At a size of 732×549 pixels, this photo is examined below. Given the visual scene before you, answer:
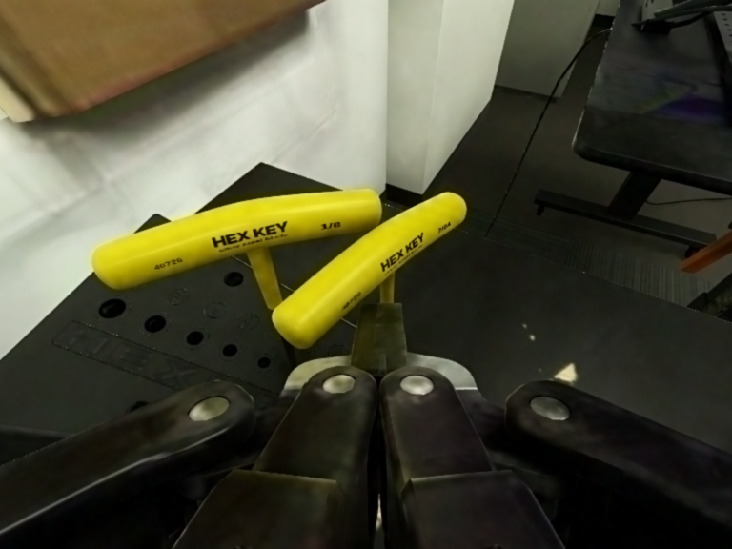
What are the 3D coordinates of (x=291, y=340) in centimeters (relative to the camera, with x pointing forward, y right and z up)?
(8.7, -1.8, -1.6)

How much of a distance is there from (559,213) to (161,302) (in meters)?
1.484

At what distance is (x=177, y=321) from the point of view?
0.599ft

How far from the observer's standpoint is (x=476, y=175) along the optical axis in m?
1.526

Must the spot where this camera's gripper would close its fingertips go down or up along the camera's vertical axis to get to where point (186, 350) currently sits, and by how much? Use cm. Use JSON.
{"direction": "down", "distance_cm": 1.9}

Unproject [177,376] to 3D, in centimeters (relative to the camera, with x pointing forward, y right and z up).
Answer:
(16.7, -8.5, -4.7)

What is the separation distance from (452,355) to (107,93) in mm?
468

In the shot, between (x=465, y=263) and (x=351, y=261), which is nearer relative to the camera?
(x=351, y=261)

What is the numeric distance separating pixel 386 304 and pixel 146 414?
0.193 feet

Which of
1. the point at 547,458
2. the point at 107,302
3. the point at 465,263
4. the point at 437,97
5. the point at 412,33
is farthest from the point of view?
the point at 437,97

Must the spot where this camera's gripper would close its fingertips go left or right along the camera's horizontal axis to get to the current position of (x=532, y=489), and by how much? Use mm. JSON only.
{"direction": "right", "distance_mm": 17}

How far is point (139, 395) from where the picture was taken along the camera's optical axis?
161 millimetres

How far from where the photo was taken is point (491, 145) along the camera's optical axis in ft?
5.500

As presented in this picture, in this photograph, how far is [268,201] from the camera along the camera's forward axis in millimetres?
100

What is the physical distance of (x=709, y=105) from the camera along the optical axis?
0.361 meters

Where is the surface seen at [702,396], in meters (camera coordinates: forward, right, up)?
(0.182, 0.186, -0.067)

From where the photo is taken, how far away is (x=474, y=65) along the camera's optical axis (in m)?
1.309

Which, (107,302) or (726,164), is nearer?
(107,302)

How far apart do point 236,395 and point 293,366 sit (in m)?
0.117

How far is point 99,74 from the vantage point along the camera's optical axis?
40.1 centimetres

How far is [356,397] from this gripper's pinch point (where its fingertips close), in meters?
0.051

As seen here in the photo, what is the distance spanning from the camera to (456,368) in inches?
2.73

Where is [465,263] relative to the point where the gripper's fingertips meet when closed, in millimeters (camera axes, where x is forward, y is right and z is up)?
(147, 68, 26)

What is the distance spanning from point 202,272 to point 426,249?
0.149 meters

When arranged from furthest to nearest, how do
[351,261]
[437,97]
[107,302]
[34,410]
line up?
[437,97] → [107,302] → [34,410] → [351,261]

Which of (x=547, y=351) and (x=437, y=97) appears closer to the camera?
(x=547, y=351)

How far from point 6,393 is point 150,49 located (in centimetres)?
43.6
